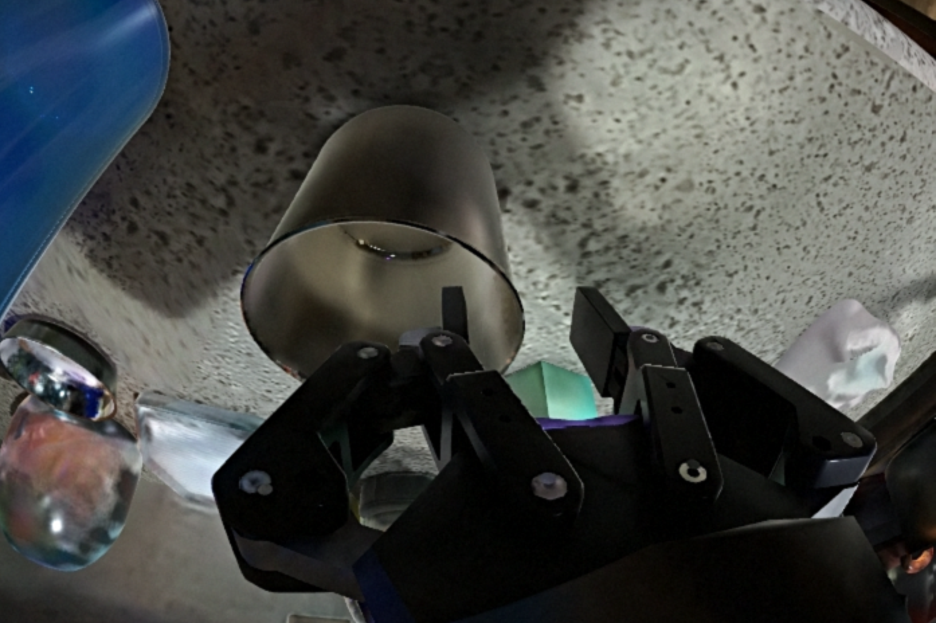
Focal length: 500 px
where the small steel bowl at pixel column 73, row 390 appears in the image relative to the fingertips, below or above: below
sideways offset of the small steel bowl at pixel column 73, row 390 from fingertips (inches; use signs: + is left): 13.4
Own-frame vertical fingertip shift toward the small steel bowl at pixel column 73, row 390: down
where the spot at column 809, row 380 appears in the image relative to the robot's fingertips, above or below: below
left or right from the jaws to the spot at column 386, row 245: left
